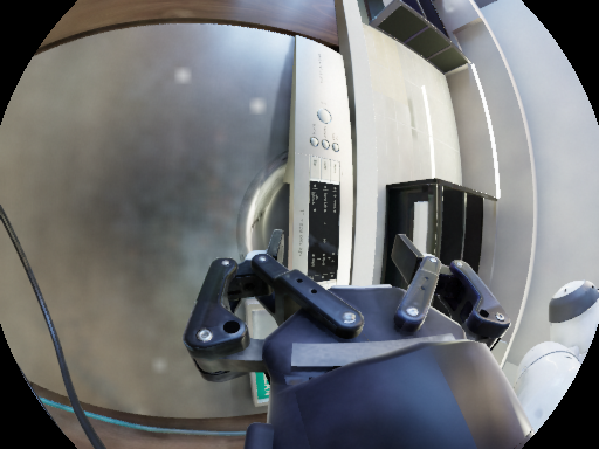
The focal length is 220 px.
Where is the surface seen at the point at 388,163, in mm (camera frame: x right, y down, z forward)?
(489, -335, 1086)

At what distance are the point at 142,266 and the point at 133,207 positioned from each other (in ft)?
0.211

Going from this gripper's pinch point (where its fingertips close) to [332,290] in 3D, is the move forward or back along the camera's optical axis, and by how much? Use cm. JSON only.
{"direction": "back", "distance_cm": 7.7}

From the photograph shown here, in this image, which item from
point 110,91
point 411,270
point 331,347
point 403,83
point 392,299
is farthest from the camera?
point 403,83

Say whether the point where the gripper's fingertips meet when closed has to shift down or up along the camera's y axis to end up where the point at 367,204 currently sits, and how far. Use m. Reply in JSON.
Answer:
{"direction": "up", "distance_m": 0.038}

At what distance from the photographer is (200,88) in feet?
0.669

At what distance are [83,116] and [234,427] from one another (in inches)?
20.07

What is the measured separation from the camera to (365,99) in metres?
0.286

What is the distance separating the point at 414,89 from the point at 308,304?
1.697 metres

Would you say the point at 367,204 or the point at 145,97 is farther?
the point at 367,204

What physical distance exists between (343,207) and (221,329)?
0.226 m

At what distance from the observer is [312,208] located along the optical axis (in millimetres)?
247

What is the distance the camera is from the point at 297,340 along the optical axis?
0.067 metres

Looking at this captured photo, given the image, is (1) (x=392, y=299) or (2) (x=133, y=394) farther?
(2) (x=133, y=394)

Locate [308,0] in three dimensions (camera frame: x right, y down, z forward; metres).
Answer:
(0.016, -0.421, 0.252)

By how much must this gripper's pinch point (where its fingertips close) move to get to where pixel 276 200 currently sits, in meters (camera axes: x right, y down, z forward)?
(-0.057, -0.039, 0.093)

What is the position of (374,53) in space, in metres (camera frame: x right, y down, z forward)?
(0.492, -1.118, 1.048)

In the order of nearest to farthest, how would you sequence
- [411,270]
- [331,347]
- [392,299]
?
1. [331,347]
2. [392,299]
3. [411,270]

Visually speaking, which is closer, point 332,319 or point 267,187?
point 332,319

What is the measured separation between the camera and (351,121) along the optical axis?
29.0 cm

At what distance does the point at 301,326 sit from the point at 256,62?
0.976ft

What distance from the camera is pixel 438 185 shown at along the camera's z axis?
78.3 centimetres

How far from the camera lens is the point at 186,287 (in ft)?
0.694

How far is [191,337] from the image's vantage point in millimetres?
61

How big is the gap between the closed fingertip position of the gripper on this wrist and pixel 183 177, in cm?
16.9

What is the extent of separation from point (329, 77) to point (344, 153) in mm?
120

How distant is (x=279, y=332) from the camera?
70 millimetres
